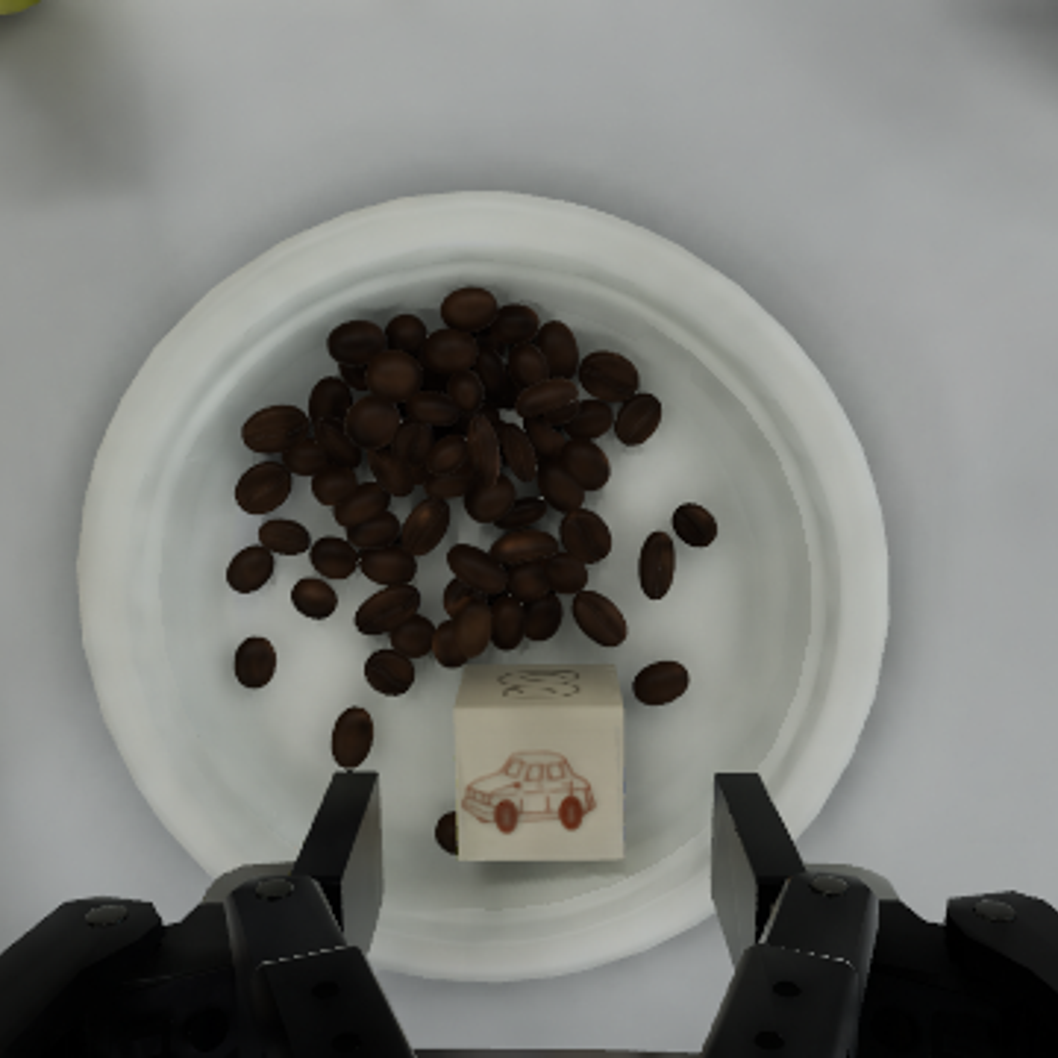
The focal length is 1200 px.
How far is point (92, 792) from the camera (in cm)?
24.8
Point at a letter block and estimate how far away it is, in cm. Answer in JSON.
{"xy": [545, 762], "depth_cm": 21.3}
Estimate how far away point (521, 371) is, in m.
0.221
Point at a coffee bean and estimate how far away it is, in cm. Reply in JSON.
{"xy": [271, 427], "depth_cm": 22.4}
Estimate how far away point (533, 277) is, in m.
0.216
